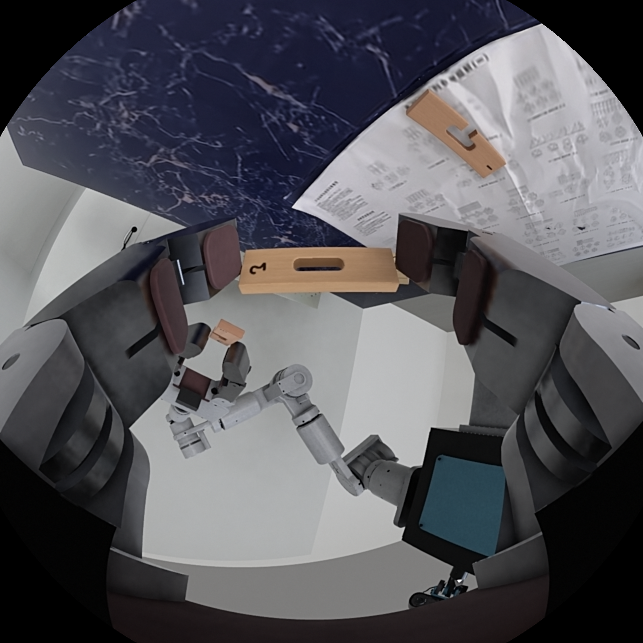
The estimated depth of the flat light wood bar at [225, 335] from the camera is 267 mm.
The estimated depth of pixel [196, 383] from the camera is 396 mm.
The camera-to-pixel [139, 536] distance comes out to 28 mm.
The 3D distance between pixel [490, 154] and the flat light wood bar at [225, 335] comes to 311 mm.
